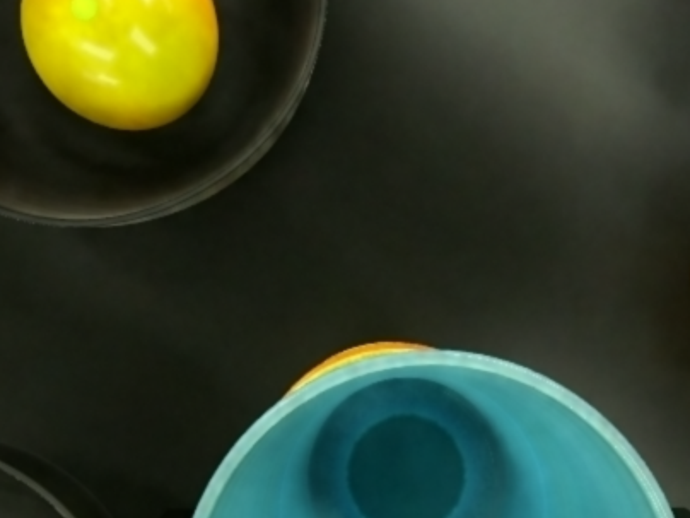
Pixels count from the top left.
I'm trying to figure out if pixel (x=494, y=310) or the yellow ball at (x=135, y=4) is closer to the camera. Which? The yellow ball at (x=135, y=4)
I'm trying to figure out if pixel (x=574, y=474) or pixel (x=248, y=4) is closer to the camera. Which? Pixel (x=574, y=474)
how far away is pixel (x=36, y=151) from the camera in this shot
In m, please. 0.284 m
